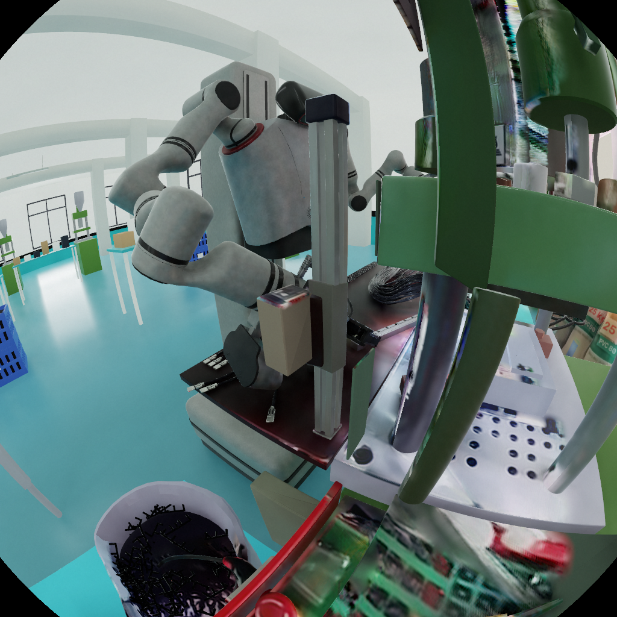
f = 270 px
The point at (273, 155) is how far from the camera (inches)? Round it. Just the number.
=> 20
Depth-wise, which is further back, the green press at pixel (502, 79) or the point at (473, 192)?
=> green press at pixel (502, 79)
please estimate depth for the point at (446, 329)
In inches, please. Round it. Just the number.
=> 7
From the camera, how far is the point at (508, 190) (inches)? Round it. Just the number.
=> 4
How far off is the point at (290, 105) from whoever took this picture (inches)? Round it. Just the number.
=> 19
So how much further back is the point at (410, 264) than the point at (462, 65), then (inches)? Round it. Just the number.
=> 3
